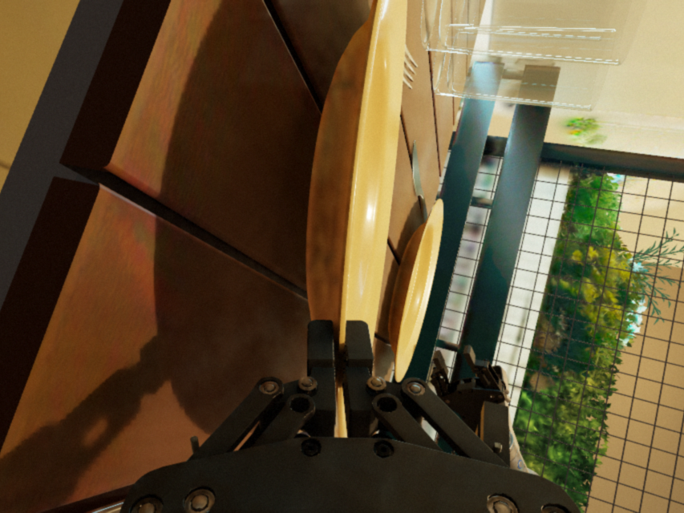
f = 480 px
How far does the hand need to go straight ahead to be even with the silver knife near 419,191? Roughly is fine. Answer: Estimated 15in.
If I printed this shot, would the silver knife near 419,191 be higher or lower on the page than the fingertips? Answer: The silver knife near 419,191 is higher in the shot.
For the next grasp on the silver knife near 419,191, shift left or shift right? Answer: Looks like right.
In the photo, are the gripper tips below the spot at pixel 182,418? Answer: No.
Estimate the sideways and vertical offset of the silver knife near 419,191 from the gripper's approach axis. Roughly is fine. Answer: You'd move 4in to the right and 4in down.
